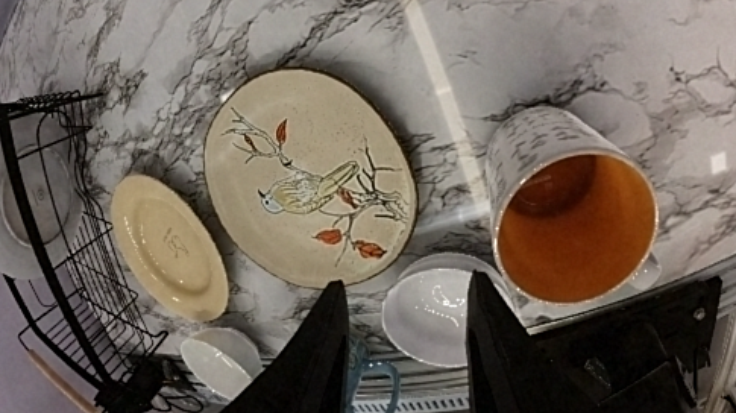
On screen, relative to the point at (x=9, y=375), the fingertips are higher.
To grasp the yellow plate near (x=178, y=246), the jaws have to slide left.
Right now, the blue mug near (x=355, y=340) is 29.0 cm from the gripper tips.
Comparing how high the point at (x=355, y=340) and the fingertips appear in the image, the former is lower.
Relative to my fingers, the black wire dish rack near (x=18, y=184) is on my left.
